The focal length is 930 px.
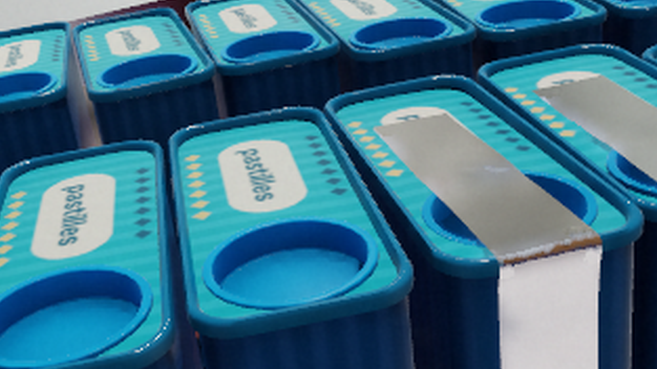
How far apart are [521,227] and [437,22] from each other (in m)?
0.126

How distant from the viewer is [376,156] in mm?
181

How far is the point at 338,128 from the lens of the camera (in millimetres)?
192

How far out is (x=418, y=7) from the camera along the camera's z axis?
276 millimetres

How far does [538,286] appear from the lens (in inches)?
5.57

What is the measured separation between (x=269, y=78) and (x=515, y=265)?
0.121 metres

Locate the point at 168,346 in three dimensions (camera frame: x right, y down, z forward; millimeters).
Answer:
(-22, 23, 129)

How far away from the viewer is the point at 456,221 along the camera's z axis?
0.164 metres

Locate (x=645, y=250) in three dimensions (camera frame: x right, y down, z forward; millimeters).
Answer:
(51, 11, 153)

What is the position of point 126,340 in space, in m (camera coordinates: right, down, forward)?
(-0.029, 0.022, 0.131)

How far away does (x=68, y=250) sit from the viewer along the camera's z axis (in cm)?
15.8

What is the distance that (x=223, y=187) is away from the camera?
17.5cm

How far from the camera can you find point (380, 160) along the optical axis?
0.179 m

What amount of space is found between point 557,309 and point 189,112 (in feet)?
0.413

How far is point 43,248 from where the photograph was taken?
6.29 inches
